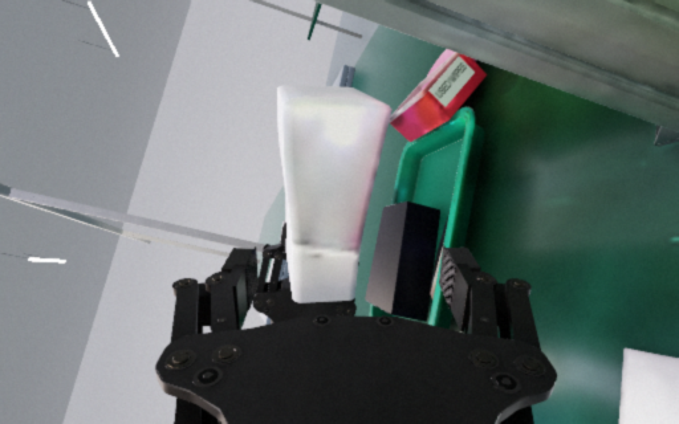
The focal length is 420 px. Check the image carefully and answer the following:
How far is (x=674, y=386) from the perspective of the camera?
0.217 metres

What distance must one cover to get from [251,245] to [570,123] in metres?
1.873

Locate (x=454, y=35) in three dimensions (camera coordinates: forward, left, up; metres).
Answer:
(0.186, -0.051, 0.079)

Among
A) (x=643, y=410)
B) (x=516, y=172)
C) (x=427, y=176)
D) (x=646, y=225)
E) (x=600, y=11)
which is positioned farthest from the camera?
(x=427, y=176)

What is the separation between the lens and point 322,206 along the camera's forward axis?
10.35 inches

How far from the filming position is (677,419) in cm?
21.2

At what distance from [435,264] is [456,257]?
35.5 centimetres

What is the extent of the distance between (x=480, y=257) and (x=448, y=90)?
0.196 metres

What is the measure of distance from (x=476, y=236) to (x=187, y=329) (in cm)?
37.5

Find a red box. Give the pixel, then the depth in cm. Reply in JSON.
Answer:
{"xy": [421, 111], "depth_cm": 50.8}

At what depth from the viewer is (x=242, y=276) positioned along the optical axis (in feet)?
0.461

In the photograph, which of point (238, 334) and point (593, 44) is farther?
point (593, 44)

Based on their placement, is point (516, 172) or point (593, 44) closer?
point (593, 44)

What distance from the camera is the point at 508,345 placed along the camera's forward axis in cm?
10.2

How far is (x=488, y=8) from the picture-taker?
6.54 inches

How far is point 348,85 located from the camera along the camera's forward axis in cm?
140.1

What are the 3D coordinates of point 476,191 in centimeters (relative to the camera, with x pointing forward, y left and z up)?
(46.0, -15.1, 2.3)

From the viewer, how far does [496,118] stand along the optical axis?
1.497 ft
